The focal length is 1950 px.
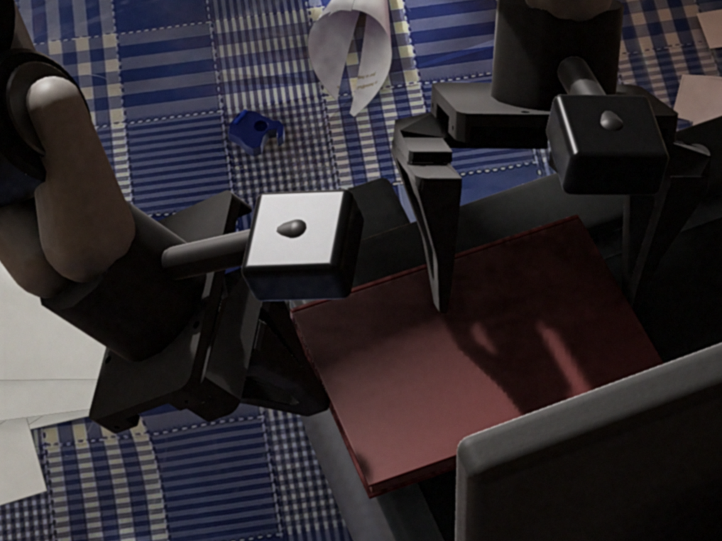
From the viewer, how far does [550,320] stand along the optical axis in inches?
36.17

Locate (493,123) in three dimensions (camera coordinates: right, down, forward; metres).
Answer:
(0.058, -0.064, 0.858)

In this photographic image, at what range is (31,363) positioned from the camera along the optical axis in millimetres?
1135

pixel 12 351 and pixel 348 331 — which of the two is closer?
pixel 348 331

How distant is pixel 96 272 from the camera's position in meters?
0.800

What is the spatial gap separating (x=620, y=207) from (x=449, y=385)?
0.504 ft

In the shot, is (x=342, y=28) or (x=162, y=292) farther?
(x=342, y=28)

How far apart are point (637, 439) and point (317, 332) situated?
0.790ft

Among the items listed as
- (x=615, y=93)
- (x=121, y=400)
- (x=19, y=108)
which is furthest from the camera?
(x=615, y=93)

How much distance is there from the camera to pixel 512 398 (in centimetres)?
89.4

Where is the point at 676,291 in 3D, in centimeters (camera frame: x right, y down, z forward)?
(15.7, 1.0, 97.5)

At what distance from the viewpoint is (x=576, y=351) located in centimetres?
90.8

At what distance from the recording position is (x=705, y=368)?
2.338 feet

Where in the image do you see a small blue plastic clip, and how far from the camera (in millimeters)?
[253,123], 1224 millimeters

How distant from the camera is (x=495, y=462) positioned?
0.695 meters

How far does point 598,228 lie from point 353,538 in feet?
0.708

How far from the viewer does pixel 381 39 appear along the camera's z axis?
4.143 feet

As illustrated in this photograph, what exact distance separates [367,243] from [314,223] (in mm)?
201
